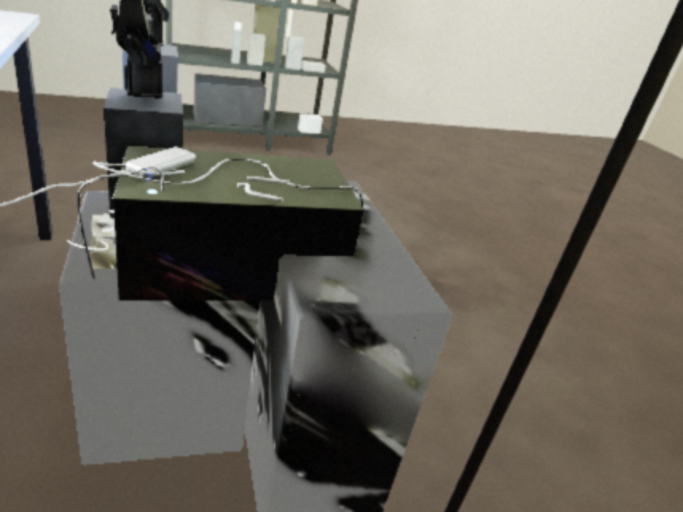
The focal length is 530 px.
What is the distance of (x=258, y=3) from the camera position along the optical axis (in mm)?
2611

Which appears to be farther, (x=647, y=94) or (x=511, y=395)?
(x=511, y=395)

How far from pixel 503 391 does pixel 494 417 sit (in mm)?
60

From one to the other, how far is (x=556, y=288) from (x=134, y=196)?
652 millimetres

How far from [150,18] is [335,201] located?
0.834m

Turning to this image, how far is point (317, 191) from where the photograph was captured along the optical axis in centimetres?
92.6

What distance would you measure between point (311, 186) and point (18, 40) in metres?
0.931

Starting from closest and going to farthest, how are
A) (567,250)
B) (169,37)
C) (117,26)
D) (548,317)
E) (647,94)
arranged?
(647,94) < (567,250) < (548,317) < (117,26) < (169,37)

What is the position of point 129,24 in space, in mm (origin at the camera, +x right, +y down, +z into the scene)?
(-371, -405, 903)

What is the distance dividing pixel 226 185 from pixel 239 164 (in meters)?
0.101

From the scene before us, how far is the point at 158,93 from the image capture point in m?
0.992

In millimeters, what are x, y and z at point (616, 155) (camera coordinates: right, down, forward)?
(352, -130, 704)

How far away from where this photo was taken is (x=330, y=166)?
1.043m

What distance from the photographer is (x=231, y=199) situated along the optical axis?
84.0 centimetres

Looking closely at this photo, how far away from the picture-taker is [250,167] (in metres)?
0.968

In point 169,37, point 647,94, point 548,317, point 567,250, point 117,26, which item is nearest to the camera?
point 647,94

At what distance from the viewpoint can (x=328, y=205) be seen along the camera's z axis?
2.895 ft

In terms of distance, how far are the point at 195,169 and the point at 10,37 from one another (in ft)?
2.497

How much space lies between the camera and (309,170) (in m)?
1.003

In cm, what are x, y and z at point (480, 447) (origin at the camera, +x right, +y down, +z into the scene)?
(25.3, 35.4, 98.5)

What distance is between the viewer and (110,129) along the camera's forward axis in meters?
0.950

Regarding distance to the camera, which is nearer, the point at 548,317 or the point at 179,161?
the point at 548,317
